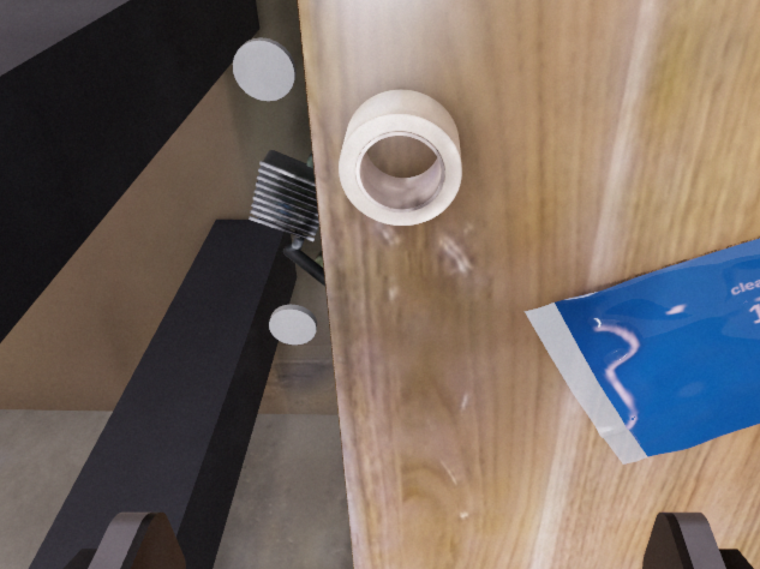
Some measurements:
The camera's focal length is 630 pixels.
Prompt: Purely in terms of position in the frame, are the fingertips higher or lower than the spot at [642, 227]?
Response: Lower.

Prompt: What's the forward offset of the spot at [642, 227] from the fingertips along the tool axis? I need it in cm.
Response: Approximately 13.9 centimeters.

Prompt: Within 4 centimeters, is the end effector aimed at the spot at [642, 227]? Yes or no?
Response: no

